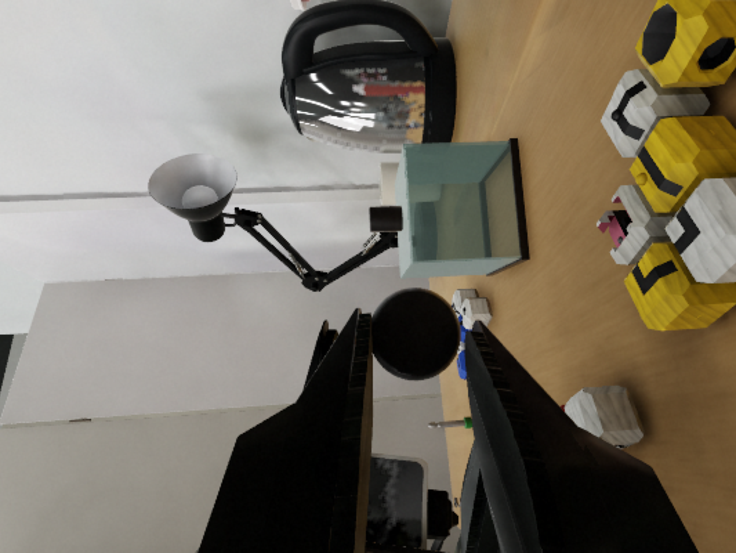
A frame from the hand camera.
Between the translucent case at pixel (x=460, y=208) and the black desk lamp at pixel (x=178, y=180), the greater distance from the camera belongs to the black desk lamp.
Between pixel (x=547, y=61) and pixel (x=116, y=75), the greater distance from the camera belongs to pixel (x=116, y=75).
Between the yellow white blocks at pixel (x=702, y=205) and pixel (x=138, y=65), the greater distance from the camera belongs to pixel (x=138, y=65).
Between pixel (x=372, y=118) and pixel (x=116, y=129), the greater distance from the camera belongs to pixel (x=116, y=129).
Between pixel (x=265, y=94) and pixel (x=272, y=317), the greater distance from the camera belongs to pixel (x=272, y=317).
The yellow white blocks at pixel (x=702, y=205) and the translucent case at pixel (x=460, y=208) are 22.6 centimeters apart.
From pixel (x=272, y=317) to the black desk lamp at pixel (x=178, y=180) it is 62.0 centimeters.
Pixel (x=116, y=129) and pixel (x=265, y=94) are 28.5 centimeters apart.
